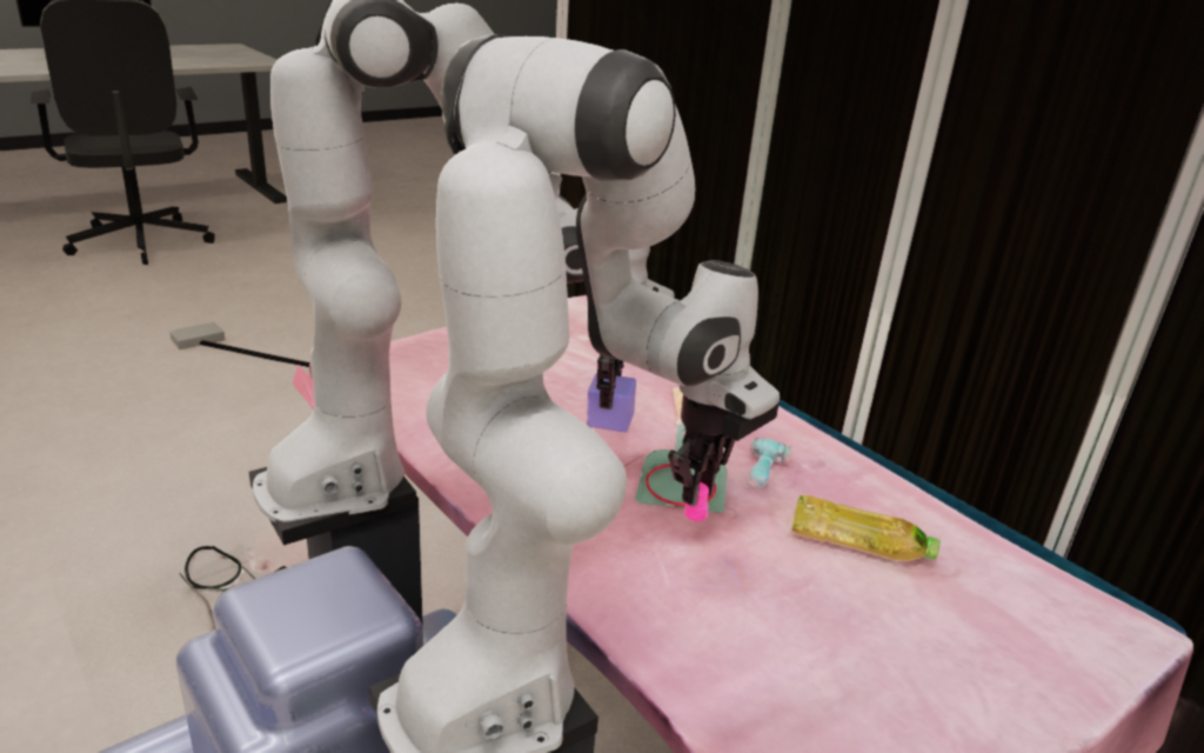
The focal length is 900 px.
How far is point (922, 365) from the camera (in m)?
1.981
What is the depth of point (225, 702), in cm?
107.5
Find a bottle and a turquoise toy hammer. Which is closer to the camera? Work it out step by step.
Bottle: pixel (825, 527), depth ~ 132.8 cm
Turquoise toy hammer: pixel (777, 453), depth ~ 153.3 cm
Depths: 132.8 < 153.3
Closer: bottle
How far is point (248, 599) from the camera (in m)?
1.127
